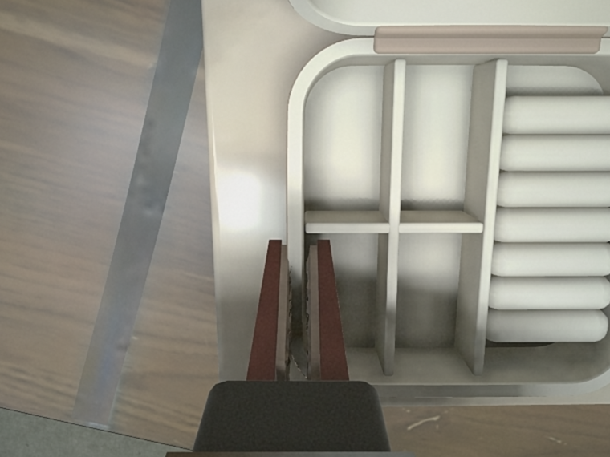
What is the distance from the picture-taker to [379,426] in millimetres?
63

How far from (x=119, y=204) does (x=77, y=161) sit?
0.105ft

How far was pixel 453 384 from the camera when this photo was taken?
0.146m

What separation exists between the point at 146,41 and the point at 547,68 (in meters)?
0.200

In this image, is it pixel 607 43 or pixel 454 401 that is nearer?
pixel 607 43

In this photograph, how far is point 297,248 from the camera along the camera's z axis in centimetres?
13.7

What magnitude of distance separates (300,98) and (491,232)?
0.063 meters

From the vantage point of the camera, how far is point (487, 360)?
0.159 metres

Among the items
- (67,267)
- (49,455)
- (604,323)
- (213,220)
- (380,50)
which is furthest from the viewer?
(49,455)

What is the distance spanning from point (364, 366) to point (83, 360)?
0.700ft

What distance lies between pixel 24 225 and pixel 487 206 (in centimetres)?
25.4

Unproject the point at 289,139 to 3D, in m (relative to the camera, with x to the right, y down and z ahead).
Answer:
(-0.004, -0.023, 0.131)

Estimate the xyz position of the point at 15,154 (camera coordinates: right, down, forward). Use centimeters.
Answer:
(-15.7, -4.0, 27.8)

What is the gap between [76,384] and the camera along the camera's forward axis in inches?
12.06

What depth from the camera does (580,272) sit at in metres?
0.144

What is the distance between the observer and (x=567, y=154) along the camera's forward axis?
0.136m

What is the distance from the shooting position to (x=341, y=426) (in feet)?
0.204

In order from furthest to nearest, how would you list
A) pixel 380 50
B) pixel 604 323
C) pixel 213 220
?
pixel 213 220
pixel 604 323
pixel 380 50

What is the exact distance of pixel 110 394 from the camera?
308mm

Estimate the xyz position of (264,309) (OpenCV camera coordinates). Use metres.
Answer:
(-0.010, 0.020, 0.124)

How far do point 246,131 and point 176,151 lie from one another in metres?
0.123

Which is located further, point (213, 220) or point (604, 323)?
point (213, 220)

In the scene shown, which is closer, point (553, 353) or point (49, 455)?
point (553, 353)
